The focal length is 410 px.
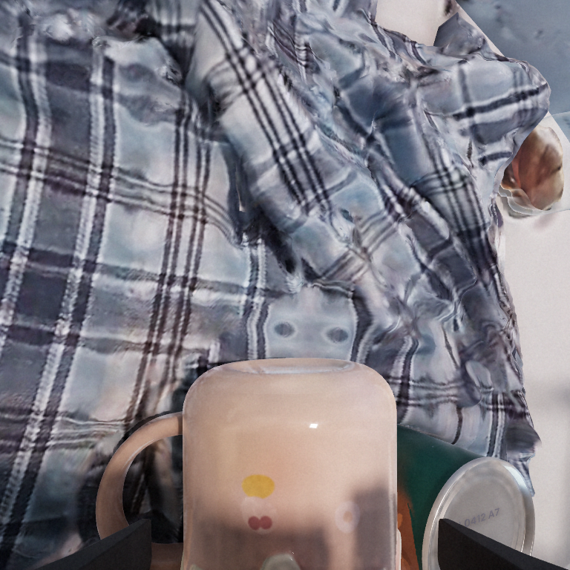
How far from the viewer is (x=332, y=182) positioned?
206 millimetres

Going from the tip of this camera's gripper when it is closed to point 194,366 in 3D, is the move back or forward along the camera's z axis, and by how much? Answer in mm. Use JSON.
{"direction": "forward", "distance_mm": 66}

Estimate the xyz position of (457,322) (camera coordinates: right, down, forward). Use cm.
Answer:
(10.4, 2.3, 24.4)

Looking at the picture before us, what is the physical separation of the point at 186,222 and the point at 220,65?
6.9 centimetres

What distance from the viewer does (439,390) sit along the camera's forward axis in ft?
0.730

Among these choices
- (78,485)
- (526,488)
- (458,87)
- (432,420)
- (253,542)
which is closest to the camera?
(253,542)

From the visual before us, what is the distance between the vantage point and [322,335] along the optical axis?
0.213 meters

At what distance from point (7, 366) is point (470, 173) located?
25.1cm

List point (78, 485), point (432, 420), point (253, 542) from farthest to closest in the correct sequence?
point (432, 420) → point (78, 485) → point (253, 542)

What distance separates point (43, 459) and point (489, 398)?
9.00 inches

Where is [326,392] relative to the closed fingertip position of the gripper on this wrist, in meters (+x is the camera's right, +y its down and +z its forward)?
(0.010, -0.043, 0.007)

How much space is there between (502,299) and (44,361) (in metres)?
0.252

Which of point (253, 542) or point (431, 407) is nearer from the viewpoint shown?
point (253, 542)

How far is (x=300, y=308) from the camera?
0.713ft

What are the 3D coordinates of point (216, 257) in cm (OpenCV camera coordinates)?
(-3.4, -1.4, 20.0)

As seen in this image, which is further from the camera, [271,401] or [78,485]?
[78,485]

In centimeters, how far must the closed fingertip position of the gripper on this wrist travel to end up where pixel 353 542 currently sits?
1.9

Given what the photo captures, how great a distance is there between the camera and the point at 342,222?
0.713 ft

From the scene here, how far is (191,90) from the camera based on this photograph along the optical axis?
0.587 ft

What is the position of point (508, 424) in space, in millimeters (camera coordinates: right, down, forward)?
(133, 83, 241)

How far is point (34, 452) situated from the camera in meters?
0.161

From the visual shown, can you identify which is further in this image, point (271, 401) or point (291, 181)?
point (291, 181)

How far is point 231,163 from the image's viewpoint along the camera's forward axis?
7.65 inches

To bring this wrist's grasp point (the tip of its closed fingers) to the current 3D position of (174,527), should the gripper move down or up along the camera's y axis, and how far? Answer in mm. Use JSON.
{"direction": "down", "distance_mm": 28}

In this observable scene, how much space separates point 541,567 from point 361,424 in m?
0.057

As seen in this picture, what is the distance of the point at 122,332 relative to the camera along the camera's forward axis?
0.179 metres

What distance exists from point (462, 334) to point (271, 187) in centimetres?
14.5
